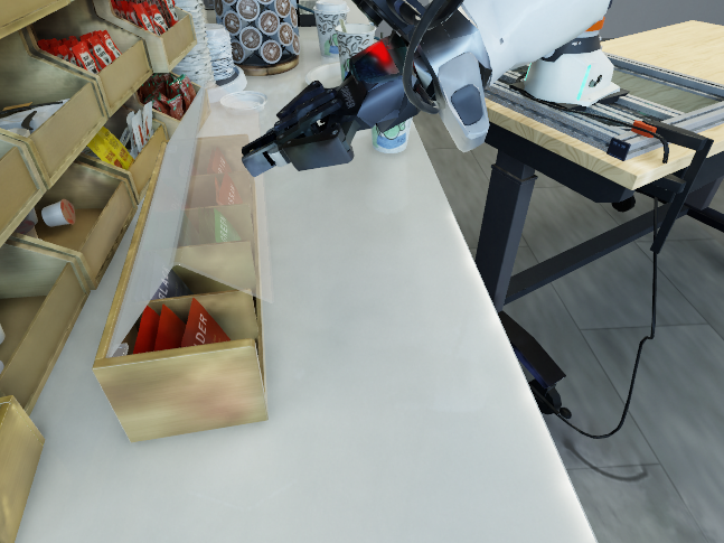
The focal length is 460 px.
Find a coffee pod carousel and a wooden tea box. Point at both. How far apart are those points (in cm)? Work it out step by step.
Coffee pod carousel: at (274, 46), depth: about 105.9 cm
Wooden tea box: at (208, 250), depth: about 31.2 cm
Offset across the image: about 44.0 cm
Depth offset = 105.9 - 31.2 = 74.7 cm
Distance = sqrt(offset across the image^2 + depth offset^2) = sqrt(44.0^2 + 74.7^2) = 86.7 cm
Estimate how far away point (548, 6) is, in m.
0.366
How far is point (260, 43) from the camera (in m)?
1.039
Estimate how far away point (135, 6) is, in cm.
65.3
